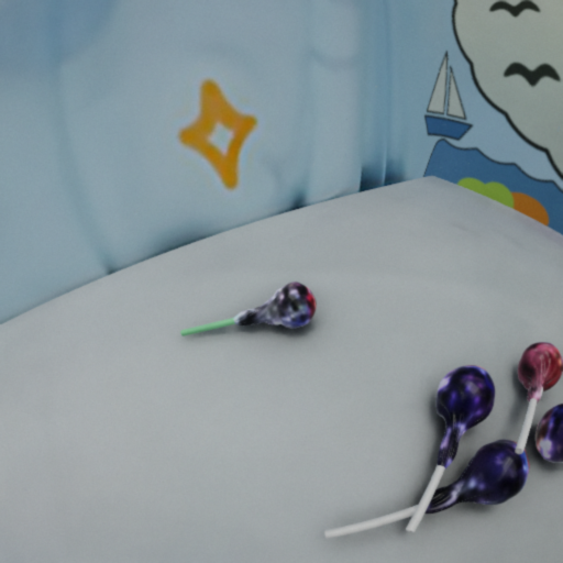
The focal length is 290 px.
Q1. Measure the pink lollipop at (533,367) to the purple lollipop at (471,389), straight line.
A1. From the pink lollipop at (533,367) to the purple lollipop at (471,389) it is 5.0cm.

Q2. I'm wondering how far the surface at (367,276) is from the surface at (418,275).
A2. The real-world distance between the surface at (418,275) and the surface at (367,276) is approximately 3.9cm.

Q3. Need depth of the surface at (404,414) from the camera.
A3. As far as I can tell, the surface at (404,414) is 10.9cm from the camera.

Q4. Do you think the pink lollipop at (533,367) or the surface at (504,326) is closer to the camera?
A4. Between the pink lollipop at (533,367) and the surface at (504,326), the lens is nearest to the pink lollipop at (533,367).

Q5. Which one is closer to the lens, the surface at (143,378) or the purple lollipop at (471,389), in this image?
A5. In this photo, of the surface at (143,378) and the purple lollipop at (471,389), the one closer to the camera is the purple lollipop at (471,389).

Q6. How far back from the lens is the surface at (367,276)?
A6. The camera is separated from the surface at (367,276) by 18.9cm.

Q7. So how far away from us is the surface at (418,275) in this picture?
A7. Relative to the camera, the surface at (418,275) sits at a depth of 18.8cm.

